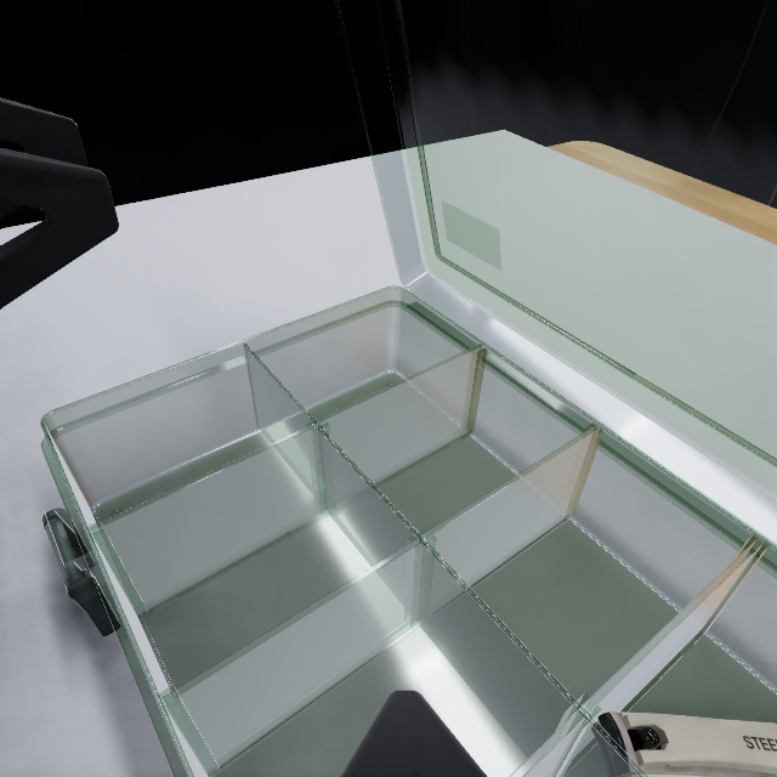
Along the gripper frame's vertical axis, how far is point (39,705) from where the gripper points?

The TCP, moving up or down in gripper coordinates to center on point (39,705), needs to go 4 cm down.

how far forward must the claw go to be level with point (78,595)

About 5 cm, forward only.

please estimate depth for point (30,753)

I'd estimate 14 cm.

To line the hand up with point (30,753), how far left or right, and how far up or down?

You'd go 9 cm to the left and 4 cm down.

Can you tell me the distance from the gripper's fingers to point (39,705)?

The gap is 11 cm.

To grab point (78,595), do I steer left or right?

That's left.

